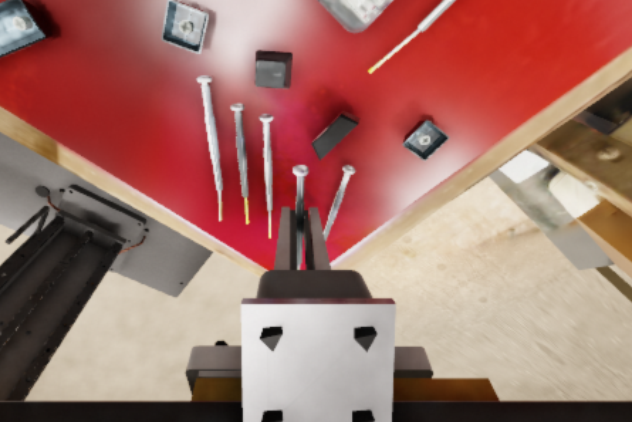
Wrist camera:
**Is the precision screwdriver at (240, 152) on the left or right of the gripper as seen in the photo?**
Left

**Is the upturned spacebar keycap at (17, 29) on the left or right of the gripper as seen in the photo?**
Left

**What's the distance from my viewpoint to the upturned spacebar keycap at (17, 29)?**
14.4cm

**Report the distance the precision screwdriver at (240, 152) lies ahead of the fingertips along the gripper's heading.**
2.9cm

